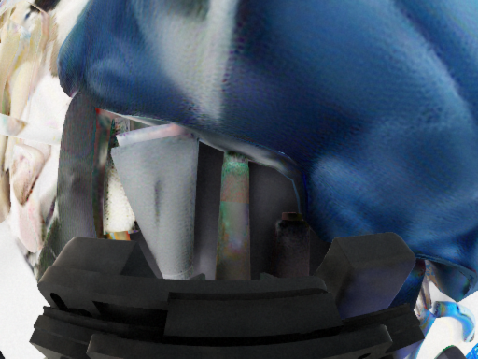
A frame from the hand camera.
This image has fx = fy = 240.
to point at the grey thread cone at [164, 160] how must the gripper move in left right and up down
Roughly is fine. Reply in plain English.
4 cm left and 8 cm up to line up with the grey thread cone at [164, 160].
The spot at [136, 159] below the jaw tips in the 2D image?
No.
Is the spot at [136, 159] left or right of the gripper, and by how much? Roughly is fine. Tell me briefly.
Probably 5 cm left.
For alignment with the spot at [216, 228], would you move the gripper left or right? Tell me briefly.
Pretty sure it's left.
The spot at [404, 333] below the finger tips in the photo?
Yes.
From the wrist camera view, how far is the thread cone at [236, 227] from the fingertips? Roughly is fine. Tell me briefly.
I'd put it at 3 cm.
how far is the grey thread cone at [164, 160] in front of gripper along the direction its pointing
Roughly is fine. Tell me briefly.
Approximately 2 cm.
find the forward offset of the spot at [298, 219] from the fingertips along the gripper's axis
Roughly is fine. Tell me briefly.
2 cm or so.
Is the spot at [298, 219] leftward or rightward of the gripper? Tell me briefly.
right
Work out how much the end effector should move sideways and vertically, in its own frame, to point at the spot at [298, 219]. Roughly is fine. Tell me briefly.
Move the gripper 5 cm right and 3 cm up.
